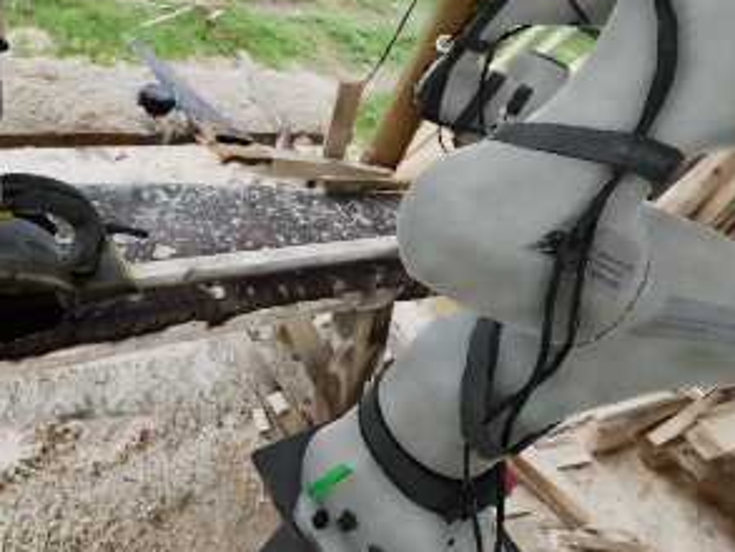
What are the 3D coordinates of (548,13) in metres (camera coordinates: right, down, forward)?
(0.180, -0.283, 0.607)

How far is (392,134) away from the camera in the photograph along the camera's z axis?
1165mm

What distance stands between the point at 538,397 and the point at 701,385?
9.5 centimetres

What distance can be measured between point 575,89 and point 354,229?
627mm

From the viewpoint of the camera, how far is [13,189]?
434 millimetres

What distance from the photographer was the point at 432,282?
0.373 meters

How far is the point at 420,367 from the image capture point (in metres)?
0.464

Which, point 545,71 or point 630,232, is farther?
point 545,71

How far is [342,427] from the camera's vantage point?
0.561 meters

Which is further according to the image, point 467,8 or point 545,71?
point 467,8

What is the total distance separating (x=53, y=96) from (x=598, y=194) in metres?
0.872

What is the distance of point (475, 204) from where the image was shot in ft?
1.117

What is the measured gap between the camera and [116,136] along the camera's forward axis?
854mm

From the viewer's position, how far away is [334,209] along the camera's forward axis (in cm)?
99.0

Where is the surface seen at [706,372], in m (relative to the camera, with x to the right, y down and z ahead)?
(0.196, 0.053, 0.406)

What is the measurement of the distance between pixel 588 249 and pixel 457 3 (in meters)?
0.813

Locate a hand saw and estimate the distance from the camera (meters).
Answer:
(199, 121), 0.950 meters
